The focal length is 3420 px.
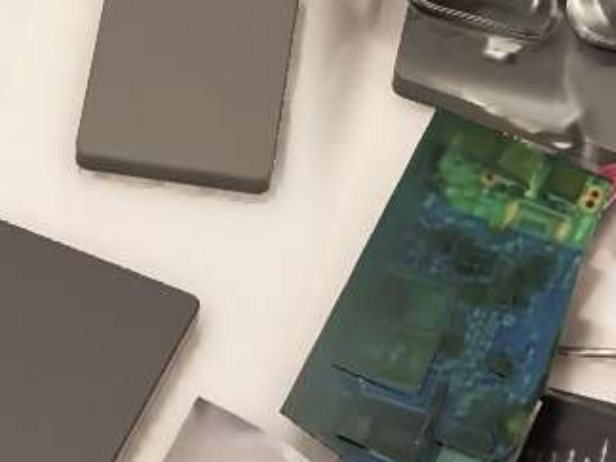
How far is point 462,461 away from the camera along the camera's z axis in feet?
4.27

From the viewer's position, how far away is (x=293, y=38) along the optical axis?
57.15 inches

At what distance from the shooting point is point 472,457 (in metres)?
1.30

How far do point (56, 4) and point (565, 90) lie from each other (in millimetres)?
218

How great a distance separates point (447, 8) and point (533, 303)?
6.16 inches

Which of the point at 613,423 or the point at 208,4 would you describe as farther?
the point at 208,4

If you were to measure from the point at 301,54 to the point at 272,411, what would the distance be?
0.603 ft

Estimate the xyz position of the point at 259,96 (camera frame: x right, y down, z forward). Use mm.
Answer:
(-20, -56, 1414)

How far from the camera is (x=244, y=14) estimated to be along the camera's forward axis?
4.727 ft

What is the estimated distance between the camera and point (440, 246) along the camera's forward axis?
1.36 meters

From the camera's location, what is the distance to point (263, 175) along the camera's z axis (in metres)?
1.39

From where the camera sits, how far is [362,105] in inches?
56.40

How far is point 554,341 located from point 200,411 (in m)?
0.14

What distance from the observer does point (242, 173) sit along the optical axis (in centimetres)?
138.9

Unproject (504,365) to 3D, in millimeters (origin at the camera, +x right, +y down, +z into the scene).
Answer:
(76, 52, 1325)
